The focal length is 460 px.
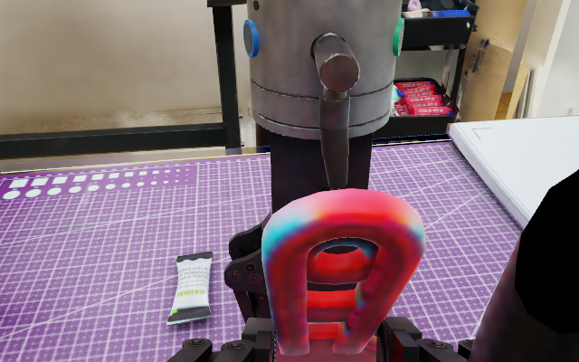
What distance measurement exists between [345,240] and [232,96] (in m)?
0.949

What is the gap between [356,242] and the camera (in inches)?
3.96

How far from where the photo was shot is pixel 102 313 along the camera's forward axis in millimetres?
296

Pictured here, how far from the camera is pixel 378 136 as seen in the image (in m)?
1.376

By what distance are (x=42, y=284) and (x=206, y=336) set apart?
127 millimetres

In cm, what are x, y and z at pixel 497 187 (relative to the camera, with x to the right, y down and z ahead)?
(17.7, 0.6, 39.0)

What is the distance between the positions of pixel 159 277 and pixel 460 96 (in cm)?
143.8

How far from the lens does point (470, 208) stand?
0.388 metres

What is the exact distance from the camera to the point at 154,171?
0.438 meters

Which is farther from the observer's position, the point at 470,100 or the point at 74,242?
the point at 470,100

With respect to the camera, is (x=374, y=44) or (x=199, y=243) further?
(x=199, y=243)

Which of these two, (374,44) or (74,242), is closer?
(374,44)

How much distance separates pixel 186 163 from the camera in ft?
1.476

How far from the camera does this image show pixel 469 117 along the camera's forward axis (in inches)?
60.96

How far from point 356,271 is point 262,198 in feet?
0.956

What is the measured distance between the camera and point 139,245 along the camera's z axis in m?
0.350

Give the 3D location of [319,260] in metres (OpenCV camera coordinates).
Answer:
(0.007, 0.019, 0.110)

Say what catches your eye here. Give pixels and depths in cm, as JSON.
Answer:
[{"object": "red plastic scraper", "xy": [284, 250], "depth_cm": 9.9}]
